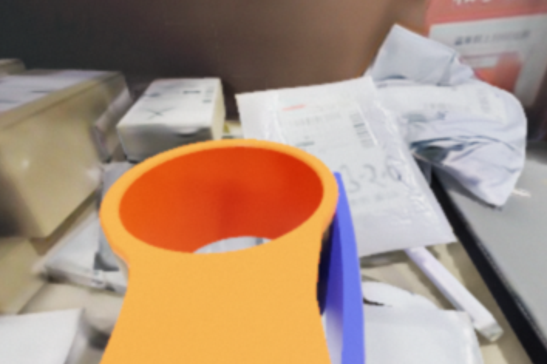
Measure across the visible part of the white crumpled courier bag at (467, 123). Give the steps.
Physical size ≈ 17.7 cm
Edge pixels: (371, 63), (523, 159)
Apparent size = √((523 - 371)² + (159 - 63)²) = 180 px
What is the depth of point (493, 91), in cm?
31.4
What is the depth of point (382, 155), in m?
0.264
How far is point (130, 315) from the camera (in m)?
0.064
